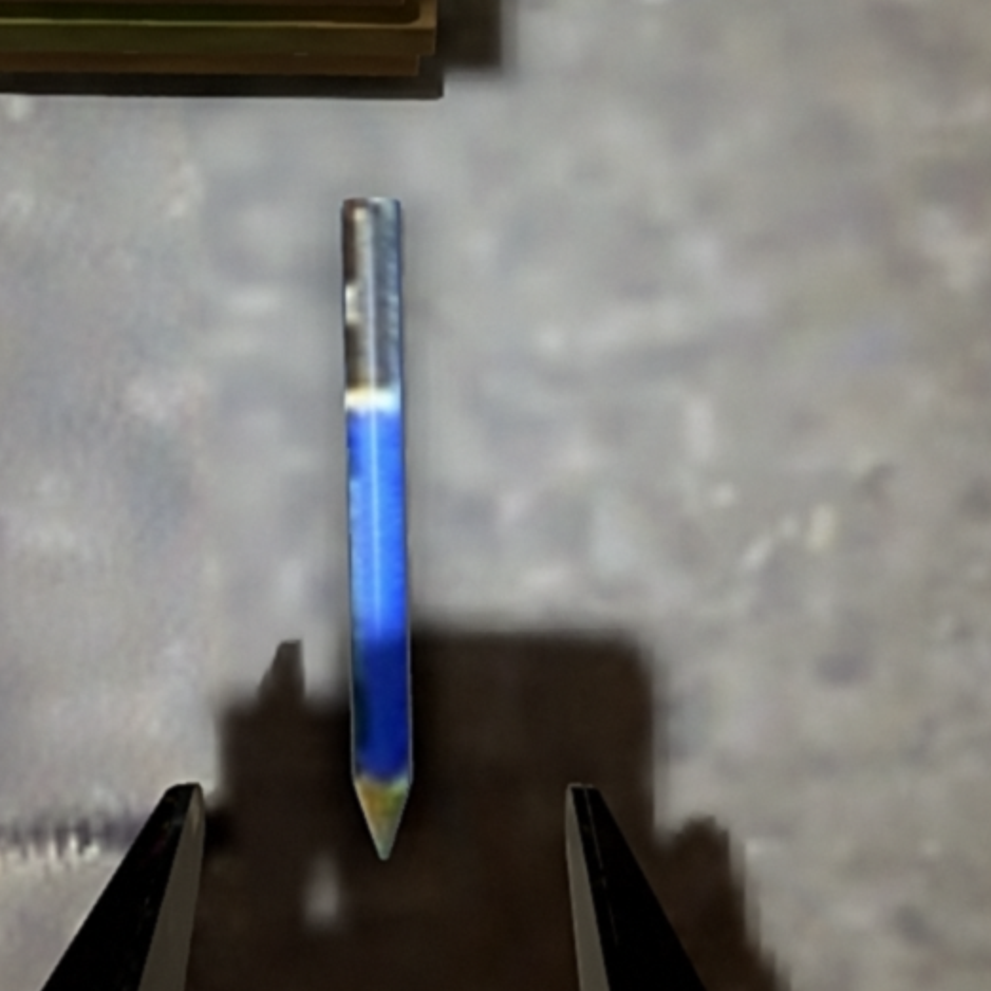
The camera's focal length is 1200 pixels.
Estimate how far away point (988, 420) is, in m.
0.17
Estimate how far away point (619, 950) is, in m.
0.09
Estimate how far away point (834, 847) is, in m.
0.17
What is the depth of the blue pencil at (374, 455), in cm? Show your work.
Actual span: about 9.1 cm
Opposite edges: (369, 197), (384, 859)
Span in pixels = sqrt((384 - 369)^2 + (859 - 197)^2) = 662 px
Distance from the camera = focal length * actual span / span in pixels = 1200 * 9.1 / 662 = 16.5 cm
